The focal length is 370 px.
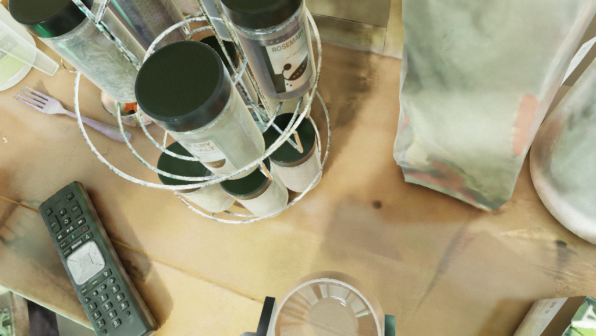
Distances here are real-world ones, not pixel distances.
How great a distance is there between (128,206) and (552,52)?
16.02 inches

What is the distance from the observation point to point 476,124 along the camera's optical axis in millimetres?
252

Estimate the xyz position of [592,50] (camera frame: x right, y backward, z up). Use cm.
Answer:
(32.0, -40.0, 12.8)

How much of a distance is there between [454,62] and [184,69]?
142 mm

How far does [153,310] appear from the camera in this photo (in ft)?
1.225

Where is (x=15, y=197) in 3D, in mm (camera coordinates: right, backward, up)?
(-339, -441, -35)

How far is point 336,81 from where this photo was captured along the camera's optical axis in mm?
431

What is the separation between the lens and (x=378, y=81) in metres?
0.424

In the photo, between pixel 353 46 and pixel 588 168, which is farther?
pixel 353 46

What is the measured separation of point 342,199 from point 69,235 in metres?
0.289

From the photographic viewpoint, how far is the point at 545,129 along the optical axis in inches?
13.24

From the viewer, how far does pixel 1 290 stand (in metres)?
0.516

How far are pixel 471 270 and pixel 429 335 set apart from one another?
2.77 inches

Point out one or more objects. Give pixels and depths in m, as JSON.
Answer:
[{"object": "metal fork", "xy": [55, 105], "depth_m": 0.475}, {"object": "black remote control", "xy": [86, 255], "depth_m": 0.375}, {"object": "wire spice rack", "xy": [261, 113], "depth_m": 0.270}]

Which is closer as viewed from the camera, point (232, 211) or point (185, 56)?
point (185, 56)

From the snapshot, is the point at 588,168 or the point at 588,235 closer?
the point at 588,168

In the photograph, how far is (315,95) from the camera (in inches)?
16.89

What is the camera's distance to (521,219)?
35.3 centimetres
